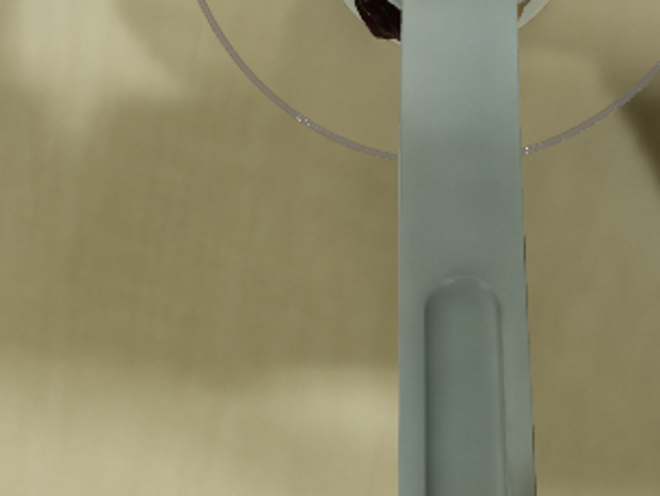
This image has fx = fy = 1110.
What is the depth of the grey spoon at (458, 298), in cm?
16.3
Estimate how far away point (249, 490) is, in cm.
27.5
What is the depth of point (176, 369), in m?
0.27
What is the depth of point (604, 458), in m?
0.26
